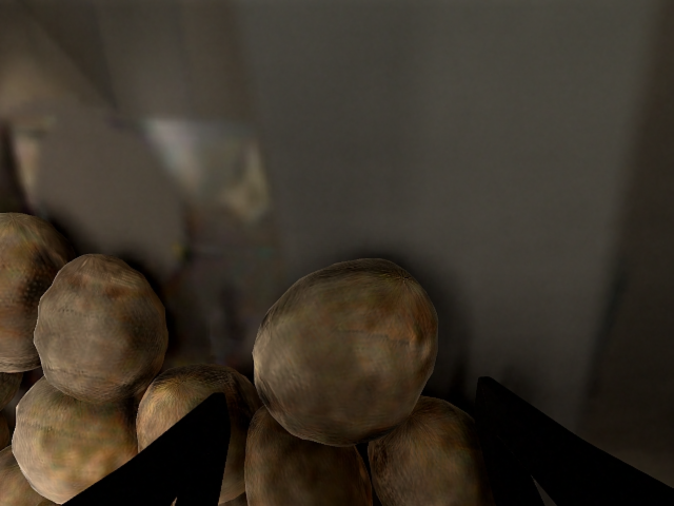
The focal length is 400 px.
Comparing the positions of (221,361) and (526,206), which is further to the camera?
(221,361)

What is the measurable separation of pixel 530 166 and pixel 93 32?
0.385 feet

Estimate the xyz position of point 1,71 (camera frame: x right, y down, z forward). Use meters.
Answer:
(-0.097, -0.053, 0.117)

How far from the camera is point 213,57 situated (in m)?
0.102

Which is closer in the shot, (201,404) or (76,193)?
(201,404)

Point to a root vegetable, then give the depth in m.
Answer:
(343, 327), 0.090 m

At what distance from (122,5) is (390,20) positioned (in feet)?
0.222

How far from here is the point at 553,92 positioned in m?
0.090

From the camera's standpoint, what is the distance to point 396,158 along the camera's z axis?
10.3cm

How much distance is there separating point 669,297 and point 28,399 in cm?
18.8

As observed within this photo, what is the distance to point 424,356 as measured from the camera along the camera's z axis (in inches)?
3.81

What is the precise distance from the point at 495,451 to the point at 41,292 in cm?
13.7

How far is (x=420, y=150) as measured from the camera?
0.332 ft

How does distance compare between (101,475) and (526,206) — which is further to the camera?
(101,475)

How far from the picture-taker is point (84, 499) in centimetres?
6.4

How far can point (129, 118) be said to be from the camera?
4.51 inches

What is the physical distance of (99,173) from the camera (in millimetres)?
125

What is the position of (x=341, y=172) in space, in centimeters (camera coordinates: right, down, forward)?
(0.1, -2.2, 10.8)
